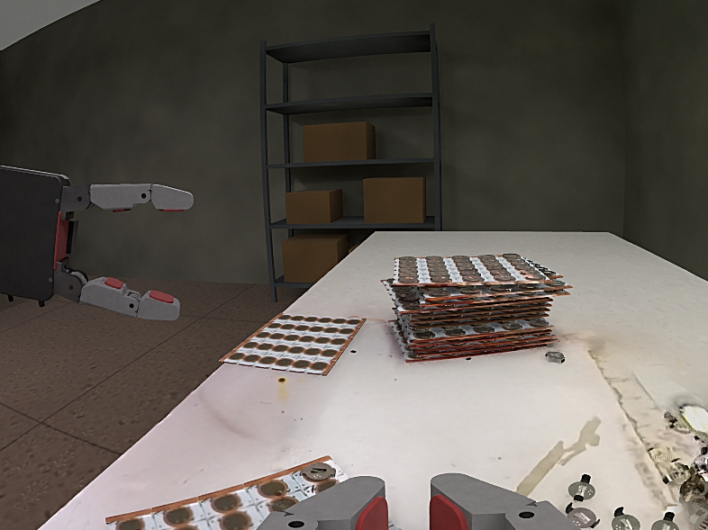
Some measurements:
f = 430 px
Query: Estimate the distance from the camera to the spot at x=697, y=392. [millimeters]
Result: 273
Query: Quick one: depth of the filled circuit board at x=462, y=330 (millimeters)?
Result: 408
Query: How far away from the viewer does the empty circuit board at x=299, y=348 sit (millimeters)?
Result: 447
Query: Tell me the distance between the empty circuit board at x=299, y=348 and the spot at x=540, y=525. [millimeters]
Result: 348
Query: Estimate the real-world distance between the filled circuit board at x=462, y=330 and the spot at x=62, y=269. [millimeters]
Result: 449
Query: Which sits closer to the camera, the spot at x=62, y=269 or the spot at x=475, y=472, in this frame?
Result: spot at x=475, y=472
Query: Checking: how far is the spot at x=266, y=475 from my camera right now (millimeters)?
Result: 251
